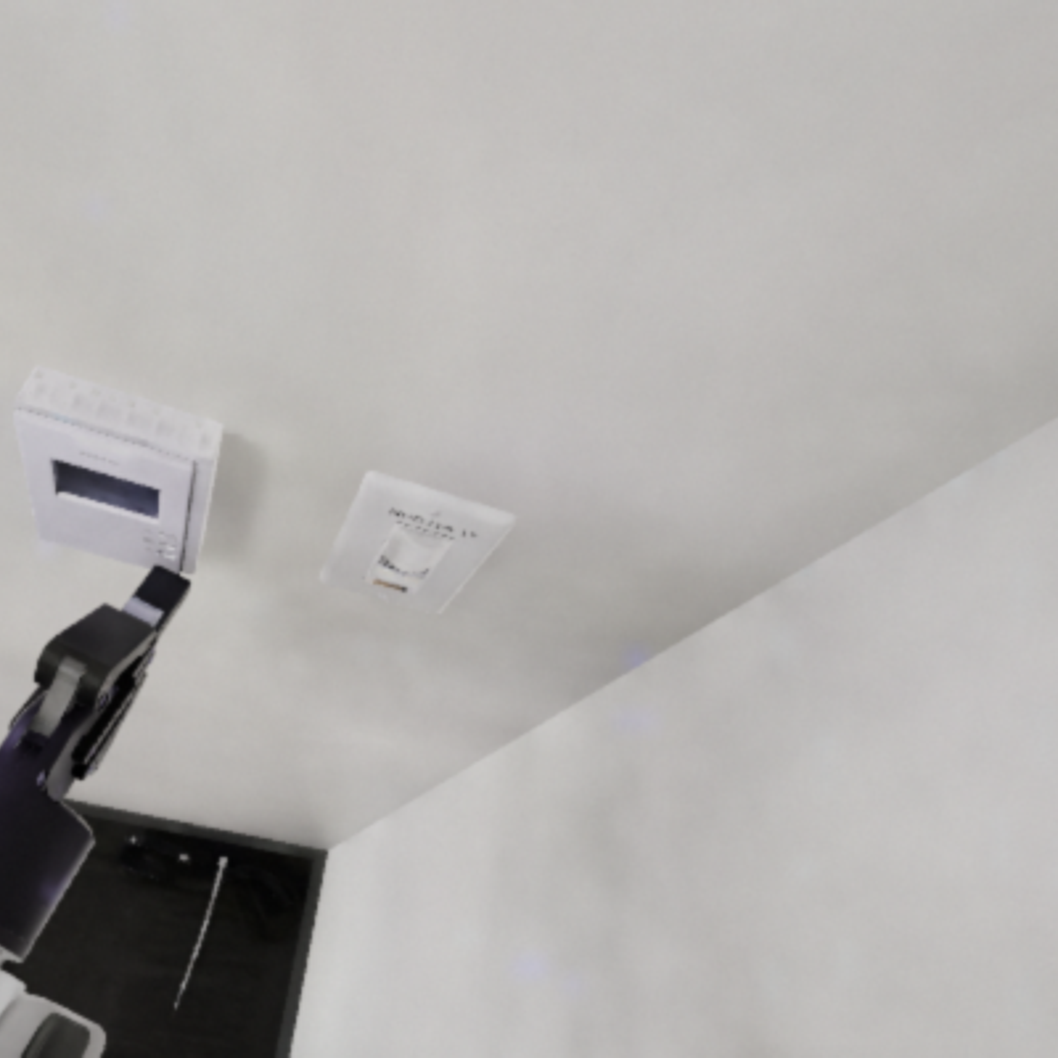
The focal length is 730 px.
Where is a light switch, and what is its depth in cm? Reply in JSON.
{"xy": [448, 538], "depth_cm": 37.7}
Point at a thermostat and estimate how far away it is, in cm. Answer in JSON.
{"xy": [80, 443], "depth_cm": 31.7}
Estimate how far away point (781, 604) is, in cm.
37.8
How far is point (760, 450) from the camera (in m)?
0.304
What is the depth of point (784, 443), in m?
0.299
